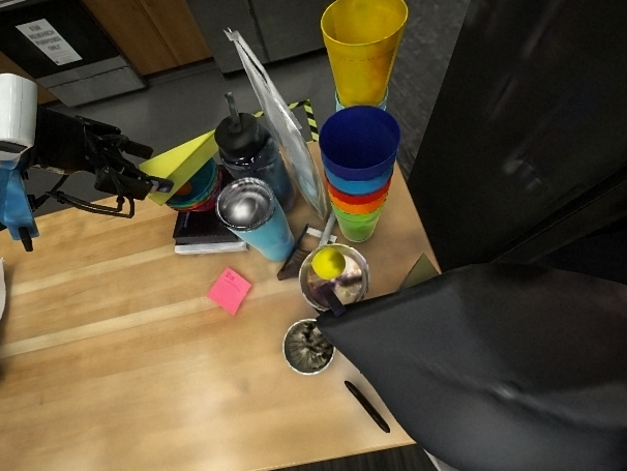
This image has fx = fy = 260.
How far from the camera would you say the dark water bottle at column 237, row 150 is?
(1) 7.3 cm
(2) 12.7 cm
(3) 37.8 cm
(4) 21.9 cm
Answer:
3
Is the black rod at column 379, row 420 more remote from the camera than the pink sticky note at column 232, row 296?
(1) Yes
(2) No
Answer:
2
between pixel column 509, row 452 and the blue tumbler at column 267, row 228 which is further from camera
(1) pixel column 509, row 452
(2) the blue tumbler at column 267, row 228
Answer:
2
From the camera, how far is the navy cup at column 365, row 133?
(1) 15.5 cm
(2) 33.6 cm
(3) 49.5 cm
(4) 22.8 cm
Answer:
2
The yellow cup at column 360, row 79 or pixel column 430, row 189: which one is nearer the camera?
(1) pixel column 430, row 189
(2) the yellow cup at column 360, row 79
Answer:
2
